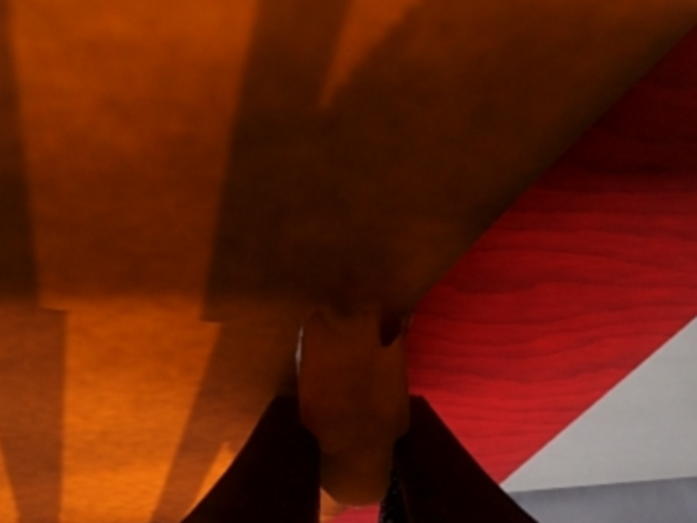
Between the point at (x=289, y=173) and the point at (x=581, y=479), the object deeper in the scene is the point at (x=581, y=479).
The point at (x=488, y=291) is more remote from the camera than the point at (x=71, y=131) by 40 millimeters.
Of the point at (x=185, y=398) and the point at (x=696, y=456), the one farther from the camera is the point at (x=696, y=456).
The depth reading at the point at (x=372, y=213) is 85 millimeters.
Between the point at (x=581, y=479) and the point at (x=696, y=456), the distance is 78 millimeters.
